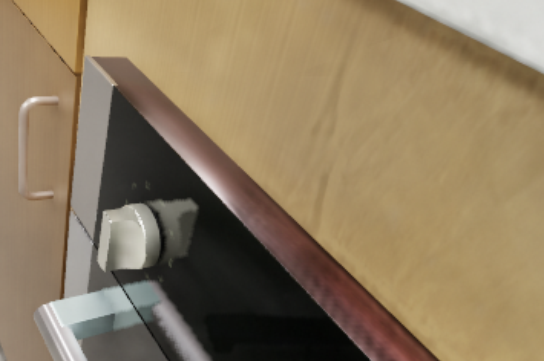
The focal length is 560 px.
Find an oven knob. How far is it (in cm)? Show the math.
Position in the image: (126, 248)
Opposite edges: (126, 205), (132, 269)
Span in pixels = √((132 - 126)² + (269 - 205)²) = 64 px
Real span ≈ 3.8 cm
Distance from the camera = focal length × real span / span in pixels = 560 × 3.8 / 64 = 33.2 cm
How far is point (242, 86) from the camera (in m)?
0.29
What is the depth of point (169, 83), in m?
0.35
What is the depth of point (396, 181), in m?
0.22
